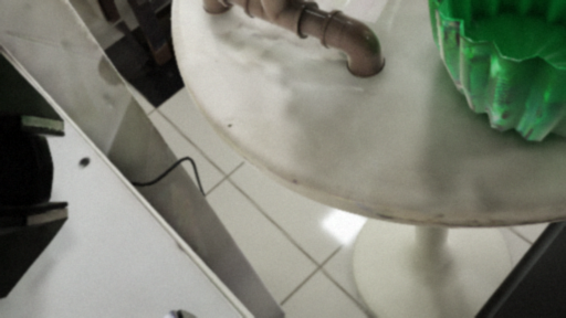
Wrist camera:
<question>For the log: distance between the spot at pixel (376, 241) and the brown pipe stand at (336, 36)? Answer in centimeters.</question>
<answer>About 93.3 cm.</answer>
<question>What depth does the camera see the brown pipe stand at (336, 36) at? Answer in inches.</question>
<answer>It's 17.1 in away.</answer>
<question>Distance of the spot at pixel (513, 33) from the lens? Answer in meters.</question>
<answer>Approximately 0.438 m.</answer>
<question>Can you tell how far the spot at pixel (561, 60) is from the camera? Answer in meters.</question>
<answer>0.414 m or so.</answer>
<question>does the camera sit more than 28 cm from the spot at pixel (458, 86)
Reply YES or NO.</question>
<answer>YES.</answer>
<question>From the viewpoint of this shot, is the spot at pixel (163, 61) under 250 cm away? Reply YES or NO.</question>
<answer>YES.</answer>
